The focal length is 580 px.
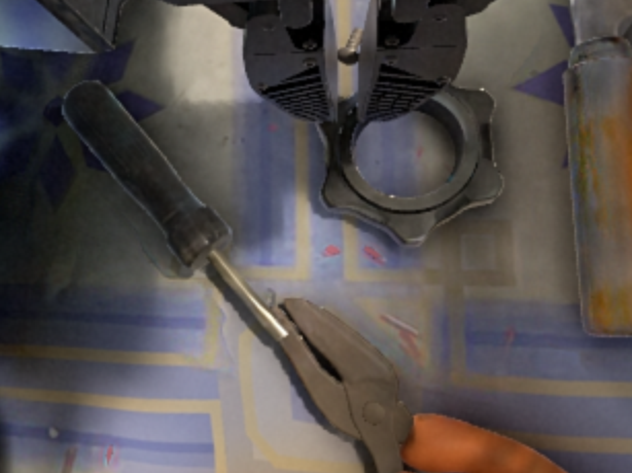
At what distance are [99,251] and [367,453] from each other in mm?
133

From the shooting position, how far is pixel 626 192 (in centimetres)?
21.6

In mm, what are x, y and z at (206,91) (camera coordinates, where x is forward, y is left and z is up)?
(249, 49, 63)

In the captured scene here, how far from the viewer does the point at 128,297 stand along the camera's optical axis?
23.6 centimetres

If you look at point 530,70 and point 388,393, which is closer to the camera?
point 388,393

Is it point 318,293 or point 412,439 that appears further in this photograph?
point 318,293

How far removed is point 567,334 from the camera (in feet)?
0.750

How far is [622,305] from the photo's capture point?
0.211 m

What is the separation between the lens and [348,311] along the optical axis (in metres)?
0.232

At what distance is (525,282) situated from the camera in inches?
9.13

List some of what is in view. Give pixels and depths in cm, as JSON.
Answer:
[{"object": "orange handled knife", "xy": [618, 243], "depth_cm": 21.3}, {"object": "dark grey screwdriver", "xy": [196, 245], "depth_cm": 21.4}, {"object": "black plastic lock nut", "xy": [431, 210], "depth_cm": 22.6}]

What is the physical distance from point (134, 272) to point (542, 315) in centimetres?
15.5

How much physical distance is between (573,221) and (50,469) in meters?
0.224

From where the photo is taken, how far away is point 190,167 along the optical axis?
24.4cm

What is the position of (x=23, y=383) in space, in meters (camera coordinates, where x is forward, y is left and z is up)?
(0.231, 0.125, -0.064)

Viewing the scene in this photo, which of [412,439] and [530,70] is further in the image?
[530,70]

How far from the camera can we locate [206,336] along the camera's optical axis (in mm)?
232

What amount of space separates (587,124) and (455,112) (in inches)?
1.64
